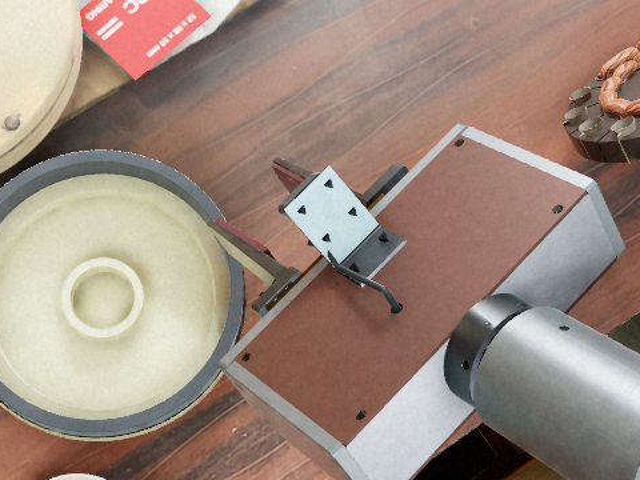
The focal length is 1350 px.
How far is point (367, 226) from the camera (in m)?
0.569
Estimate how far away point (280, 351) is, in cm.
55.2
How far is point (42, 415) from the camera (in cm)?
68.8
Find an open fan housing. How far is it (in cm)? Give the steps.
Location: (106, 338)
Opposite edges: (99, 151), (99, 441)
Span in the image = 441 - 151 = 290 px
Actual span ≈ 15.5 cm
Depth = focal length · actual span / span in the image = 1350 · 15.5 / 290 = 72.2 cm
